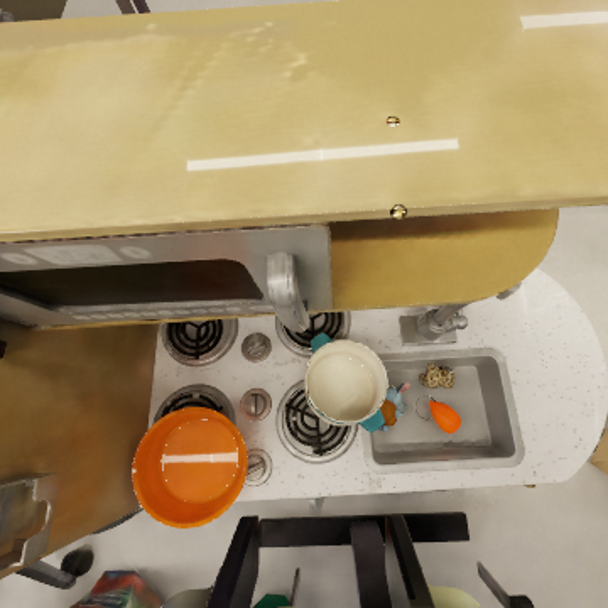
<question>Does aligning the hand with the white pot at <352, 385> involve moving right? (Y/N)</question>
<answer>Y</answer>
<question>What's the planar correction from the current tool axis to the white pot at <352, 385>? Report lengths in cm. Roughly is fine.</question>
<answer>To center the white pot at <352, 385> on the tool axis, the gripper moves 4 cm to the right and 6 cm down.</answer>
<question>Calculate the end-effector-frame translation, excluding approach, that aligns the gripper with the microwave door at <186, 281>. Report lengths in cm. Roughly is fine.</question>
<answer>Shift 11 cm to the left and 10 cm up.</answer>
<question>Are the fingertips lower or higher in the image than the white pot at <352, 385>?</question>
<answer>In the image, the fingertips appear lower than the white pot at <352, 385>.</answer>
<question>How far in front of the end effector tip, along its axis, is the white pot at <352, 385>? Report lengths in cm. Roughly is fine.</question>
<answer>Close to 41 cm.</answer>
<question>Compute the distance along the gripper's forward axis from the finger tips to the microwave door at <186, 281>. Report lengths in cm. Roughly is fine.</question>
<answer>14 cm in the pointing direction.</answer>
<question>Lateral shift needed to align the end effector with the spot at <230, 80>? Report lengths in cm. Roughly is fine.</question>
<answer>About 6 cm to the left.</answer>
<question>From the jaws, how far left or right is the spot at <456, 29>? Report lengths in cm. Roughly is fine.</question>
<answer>8 cm to the right, roughly.</answer>
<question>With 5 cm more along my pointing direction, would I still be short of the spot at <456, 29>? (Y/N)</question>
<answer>Y</answer>
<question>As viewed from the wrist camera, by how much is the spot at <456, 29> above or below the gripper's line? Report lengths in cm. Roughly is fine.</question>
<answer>Move 26 cm up.</answer>
